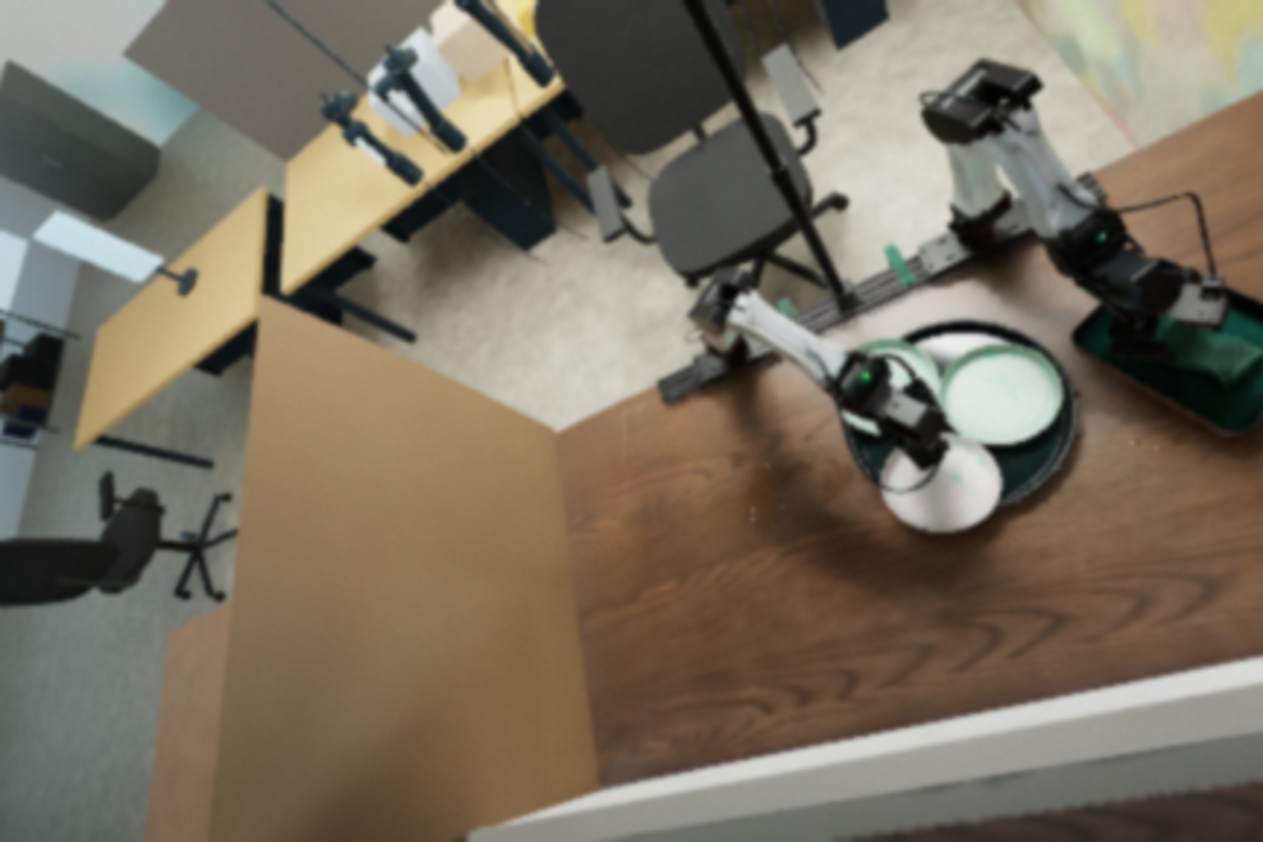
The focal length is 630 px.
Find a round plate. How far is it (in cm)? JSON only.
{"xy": [995, 410], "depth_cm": 110.8}
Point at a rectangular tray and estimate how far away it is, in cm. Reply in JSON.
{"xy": [1255, 320], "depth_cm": 95.7}
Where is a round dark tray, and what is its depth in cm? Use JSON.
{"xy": [1027, 478], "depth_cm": 105.7}
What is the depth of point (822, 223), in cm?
224.6
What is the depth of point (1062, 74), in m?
1.964
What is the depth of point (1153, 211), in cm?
107.8
